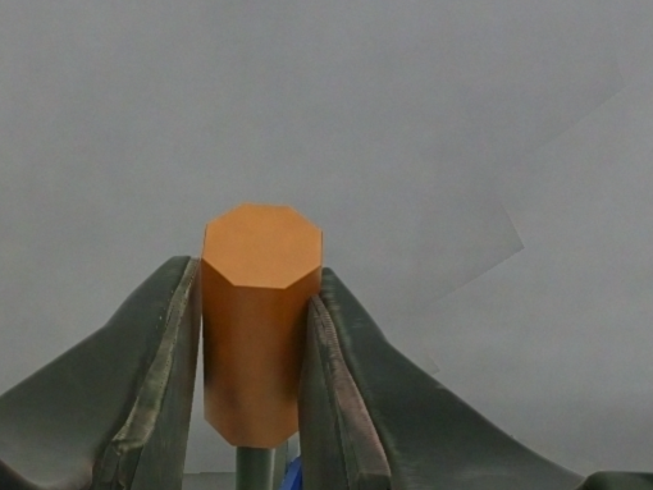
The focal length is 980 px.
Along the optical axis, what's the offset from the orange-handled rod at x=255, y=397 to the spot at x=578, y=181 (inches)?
10.3 in
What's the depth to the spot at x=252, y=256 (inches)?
5.1 in
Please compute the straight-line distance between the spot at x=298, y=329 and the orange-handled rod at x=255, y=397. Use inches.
0.6 in
